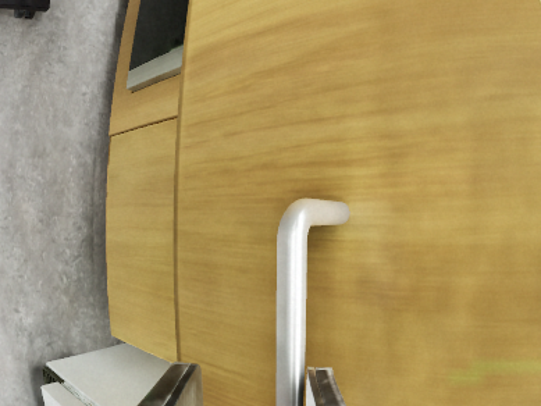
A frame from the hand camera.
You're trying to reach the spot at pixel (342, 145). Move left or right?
right
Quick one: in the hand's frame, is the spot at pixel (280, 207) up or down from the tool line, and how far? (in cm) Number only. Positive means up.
5.5
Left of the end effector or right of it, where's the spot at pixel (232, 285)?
left
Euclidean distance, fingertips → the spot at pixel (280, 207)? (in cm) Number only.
6.5
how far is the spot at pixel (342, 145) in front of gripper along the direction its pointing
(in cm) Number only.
2.1
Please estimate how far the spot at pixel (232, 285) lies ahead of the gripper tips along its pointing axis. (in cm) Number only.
4.6
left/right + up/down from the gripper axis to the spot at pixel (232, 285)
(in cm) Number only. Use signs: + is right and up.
-1.1, 2.5
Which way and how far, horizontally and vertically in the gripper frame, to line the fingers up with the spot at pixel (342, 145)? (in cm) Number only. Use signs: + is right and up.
2.8, 7.5
